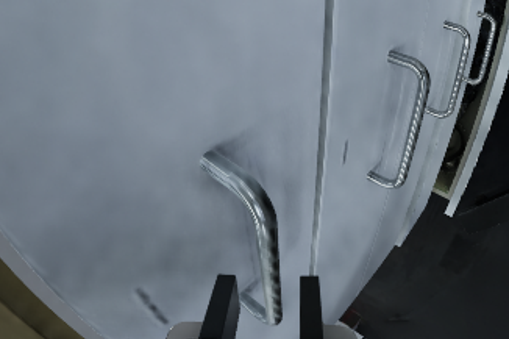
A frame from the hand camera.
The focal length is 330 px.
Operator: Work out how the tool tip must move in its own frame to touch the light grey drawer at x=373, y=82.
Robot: right: 2.3in / up: 3.1in / forward: 3.6in
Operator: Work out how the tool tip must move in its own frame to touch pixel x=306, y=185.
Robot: right: 0.7in / up: 1.0in / forward: 2.4in
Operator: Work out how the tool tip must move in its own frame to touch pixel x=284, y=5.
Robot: right: 0.3in / up: 4.4in / forward: 0.5in
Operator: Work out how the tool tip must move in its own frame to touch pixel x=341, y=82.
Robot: right: 1.3in / up: 3.2in / forward: 2.2in
